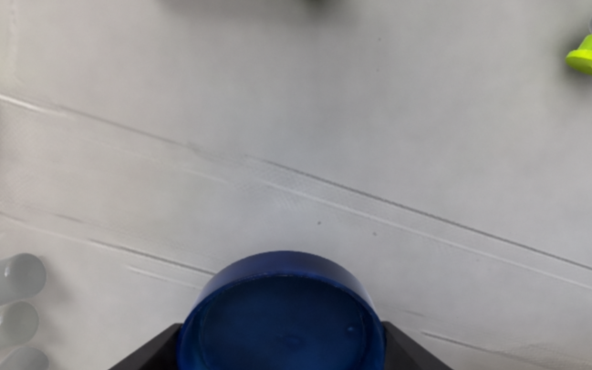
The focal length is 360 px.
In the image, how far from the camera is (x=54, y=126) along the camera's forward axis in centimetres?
14.1

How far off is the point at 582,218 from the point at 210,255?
0.543 ft

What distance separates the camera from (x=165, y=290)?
16.3 cm

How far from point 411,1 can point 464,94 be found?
0.040m

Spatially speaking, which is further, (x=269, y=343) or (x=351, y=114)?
(x=351, y=114)

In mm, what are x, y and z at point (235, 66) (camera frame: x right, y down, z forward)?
(-22, -44, 135)

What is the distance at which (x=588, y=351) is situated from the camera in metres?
0.175

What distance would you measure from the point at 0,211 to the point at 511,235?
0.218 metres

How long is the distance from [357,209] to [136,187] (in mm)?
92

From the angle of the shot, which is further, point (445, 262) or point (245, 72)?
point (445, 262)

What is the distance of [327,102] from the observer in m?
0.139

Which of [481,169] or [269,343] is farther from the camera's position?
[481,169]

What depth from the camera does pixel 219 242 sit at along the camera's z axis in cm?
15.6

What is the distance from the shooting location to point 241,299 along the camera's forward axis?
0.106 meters

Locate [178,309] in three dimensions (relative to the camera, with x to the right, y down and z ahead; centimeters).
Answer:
(-5.5, 5.8, 16.7)

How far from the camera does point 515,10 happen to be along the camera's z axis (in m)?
0.129

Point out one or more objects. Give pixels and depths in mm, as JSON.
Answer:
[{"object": "blue lid", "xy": [243, 363], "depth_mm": 114}]

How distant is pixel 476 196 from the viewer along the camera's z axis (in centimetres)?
15.0
